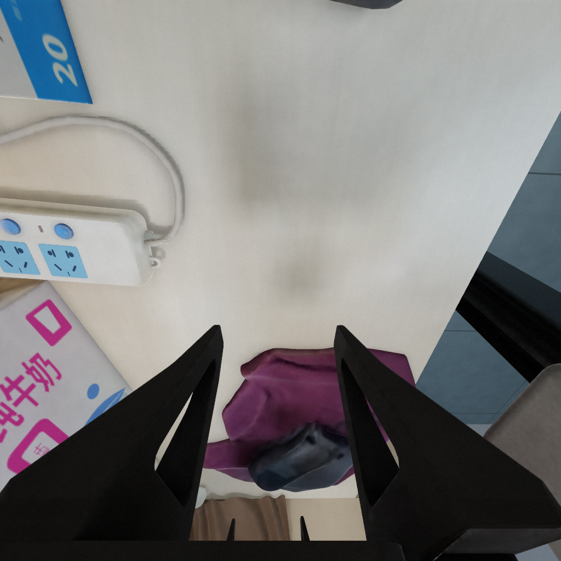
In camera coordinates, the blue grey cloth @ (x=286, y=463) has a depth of 42 cm.
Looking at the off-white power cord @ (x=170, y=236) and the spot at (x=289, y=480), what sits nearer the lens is the off-white power cord @ (x=170, y=236).
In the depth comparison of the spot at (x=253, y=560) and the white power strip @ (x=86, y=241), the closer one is the spot at (x=253, y=560).
